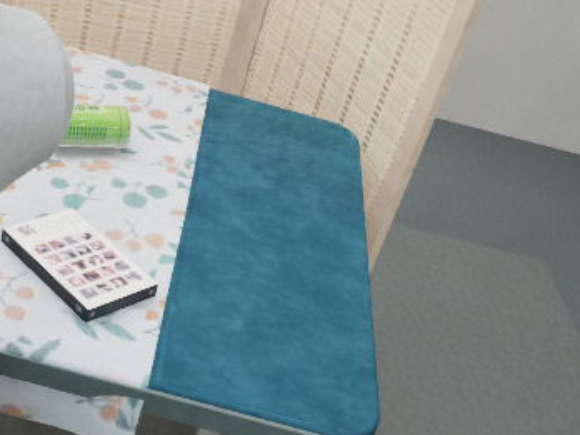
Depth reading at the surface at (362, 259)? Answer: Approx. 116.1 centimeters
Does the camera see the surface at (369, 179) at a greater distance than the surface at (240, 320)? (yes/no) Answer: Yes
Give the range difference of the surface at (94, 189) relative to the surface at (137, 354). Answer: Approx. 22.7 centimeters
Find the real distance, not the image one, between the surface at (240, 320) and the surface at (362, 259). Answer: Approx. 23.5 centimeters
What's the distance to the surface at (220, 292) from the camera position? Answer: Approx. 101.4 centimeters
